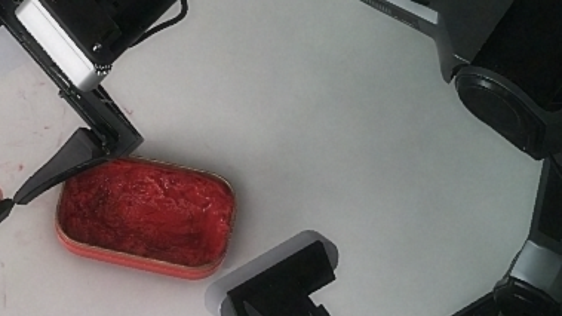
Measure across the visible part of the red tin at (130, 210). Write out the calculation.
True size ≈ 13.3 cm
Edges: (59, 195), (232, 232)
Size in pixels = √((232 − 59)² + (232 − 195)²) = 177 px
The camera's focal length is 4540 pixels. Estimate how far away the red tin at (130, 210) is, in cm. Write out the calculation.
Distance from the camera = focal length × true size / size in pixels = 4540 × 13.3 / 177 = 341.1 cm
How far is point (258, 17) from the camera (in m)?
3.487
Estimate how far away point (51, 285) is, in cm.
340.1
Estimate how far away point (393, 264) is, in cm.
340.4
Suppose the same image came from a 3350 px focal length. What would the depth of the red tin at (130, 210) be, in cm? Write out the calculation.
Distance from the camera = focal length × true size / size in pixels = 3350 × 13.3 / 177 = 251.7 cm
